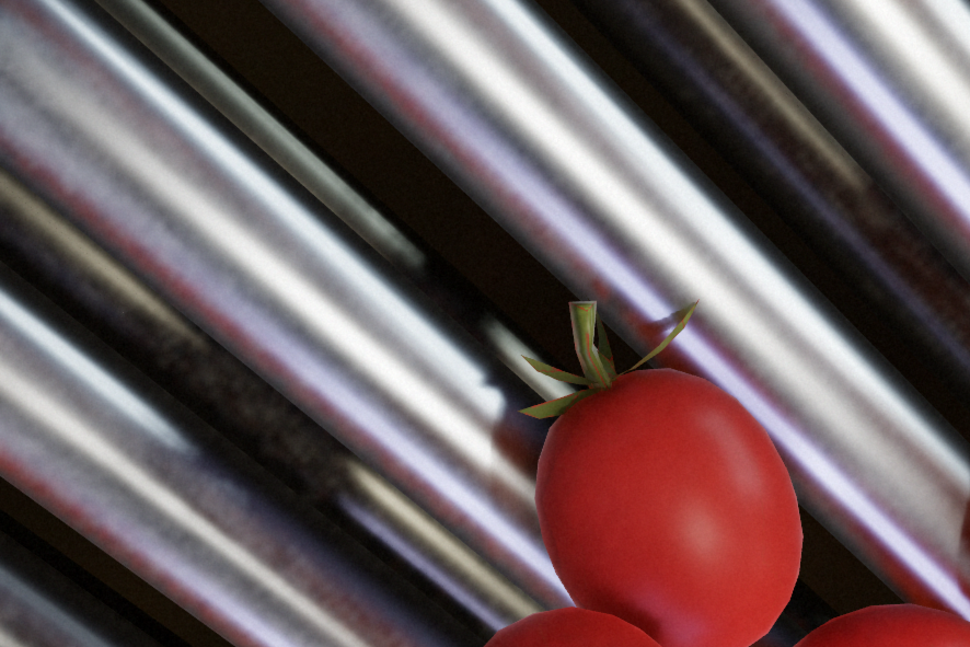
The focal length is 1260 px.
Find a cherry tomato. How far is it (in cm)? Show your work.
Pixel: (671, 561)
Edges: (538, 518), (769, 437)
Span in pixels = √((769 − 538)² + (518 − 437)²) = 245 px
Physical span ≈ 2.5 cm
Depth = focal length × physical span ÷ span in pixels = 1260 × 2.5 ÷ 245 = 12.9 cm
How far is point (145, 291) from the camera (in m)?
0.202
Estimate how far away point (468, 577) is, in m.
0.225
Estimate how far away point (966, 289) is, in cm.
20.0
